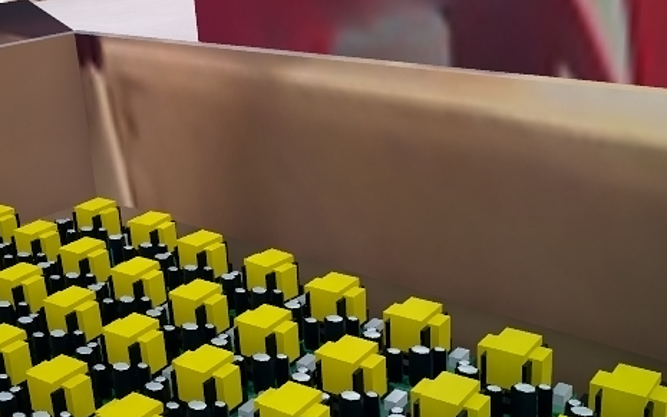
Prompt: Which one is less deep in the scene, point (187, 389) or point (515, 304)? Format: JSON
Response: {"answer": "point (187, 389)"}

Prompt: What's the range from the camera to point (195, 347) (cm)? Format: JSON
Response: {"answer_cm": 29.9}

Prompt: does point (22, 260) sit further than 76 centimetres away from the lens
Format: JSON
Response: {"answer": false}

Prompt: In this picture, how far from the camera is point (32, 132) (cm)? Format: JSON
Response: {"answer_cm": 44.1}

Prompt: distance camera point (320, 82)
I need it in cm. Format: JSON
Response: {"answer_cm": 35.8}

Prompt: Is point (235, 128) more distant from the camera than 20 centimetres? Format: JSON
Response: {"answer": true}

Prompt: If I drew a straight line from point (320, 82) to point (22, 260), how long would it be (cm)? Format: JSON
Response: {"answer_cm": 13.6}

